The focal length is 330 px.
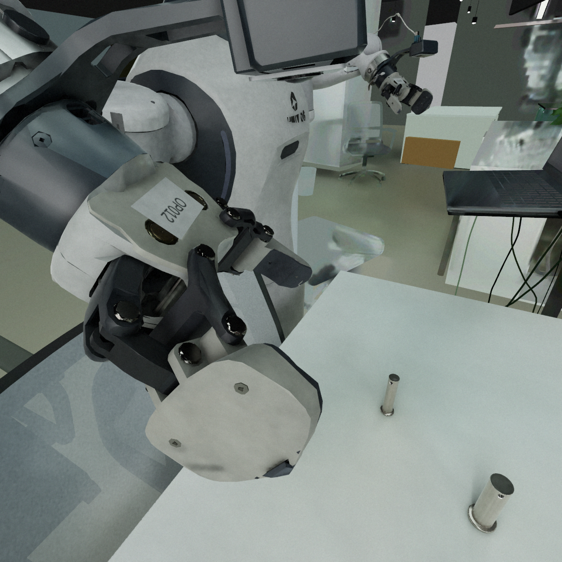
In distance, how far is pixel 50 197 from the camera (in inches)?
4.43

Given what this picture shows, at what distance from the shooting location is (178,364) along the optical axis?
10.0 cm

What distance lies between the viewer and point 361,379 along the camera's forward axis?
19.69 inches

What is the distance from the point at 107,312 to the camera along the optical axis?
9.6 centimetres

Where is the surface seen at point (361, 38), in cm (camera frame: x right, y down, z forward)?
(2.1, -6.5, 8.8)

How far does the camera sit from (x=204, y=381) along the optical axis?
97mm

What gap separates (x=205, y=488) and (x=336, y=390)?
21.3cm

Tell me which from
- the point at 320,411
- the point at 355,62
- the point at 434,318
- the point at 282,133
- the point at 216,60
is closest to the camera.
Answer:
the point at 320,411

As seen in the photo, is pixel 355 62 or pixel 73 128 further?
pixel 355 62

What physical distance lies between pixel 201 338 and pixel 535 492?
1.457 feet

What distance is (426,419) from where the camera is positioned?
1.438 ft

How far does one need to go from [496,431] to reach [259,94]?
0.571 m

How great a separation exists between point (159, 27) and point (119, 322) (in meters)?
0.094

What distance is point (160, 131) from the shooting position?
0.421 metres

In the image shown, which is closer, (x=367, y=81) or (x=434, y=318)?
(x=434, y=318)

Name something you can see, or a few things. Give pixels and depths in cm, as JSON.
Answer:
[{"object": "silver metal pin", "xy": [480, 514], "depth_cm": 32.4}, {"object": "laptop", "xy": [478, 188], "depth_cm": 77.7}]

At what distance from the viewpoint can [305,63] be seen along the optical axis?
96 millimetres

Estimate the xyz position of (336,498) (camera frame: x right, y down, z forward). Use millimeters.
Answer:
(60, 234, 356)
